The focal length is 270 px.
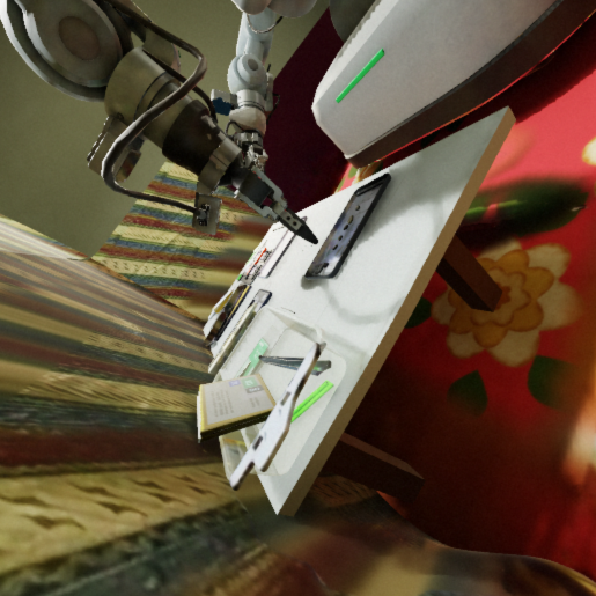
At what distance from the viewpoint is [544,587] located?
0.569 feet

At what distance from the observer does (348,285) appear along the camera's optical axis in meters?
0.28

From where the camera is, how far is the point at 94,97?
275mm

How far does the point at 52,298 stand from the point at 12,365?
8.50 inches

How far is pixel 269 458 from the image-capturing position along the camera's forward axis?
5.70 inches

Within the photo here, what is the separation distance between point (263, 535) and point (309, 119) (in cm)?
113.0

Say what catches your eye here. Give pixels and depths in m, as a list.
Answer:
- phone battery [244,402]: 0.256 m
- pink phone back cover [265,269]: 0.598 m
- clear plastic tool box [299,337]: 0.300 m

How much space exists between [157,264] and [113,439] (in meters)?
0.84

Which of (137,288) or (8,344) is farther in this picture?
(137,288)

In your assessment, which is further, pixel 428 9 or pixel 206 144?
pixel 428 9

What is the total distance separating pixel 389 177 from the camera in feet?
1.11

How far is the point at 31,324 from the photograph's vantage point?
0.26m

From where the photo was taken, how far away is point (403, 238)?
24.9 centimetres

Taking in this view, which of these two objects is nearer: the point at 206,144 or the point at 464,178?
the point at 464,178

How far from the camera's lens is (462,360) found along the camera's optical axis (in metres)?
0.35

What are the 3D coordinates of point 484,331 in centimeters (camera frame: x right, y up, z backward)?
(24.1, -4.4, -34.0)

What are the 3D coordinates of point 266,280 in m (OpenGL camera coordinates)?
(-0.059, 0.033, -0.547)

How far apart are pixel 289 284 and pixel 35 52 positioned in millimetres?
332
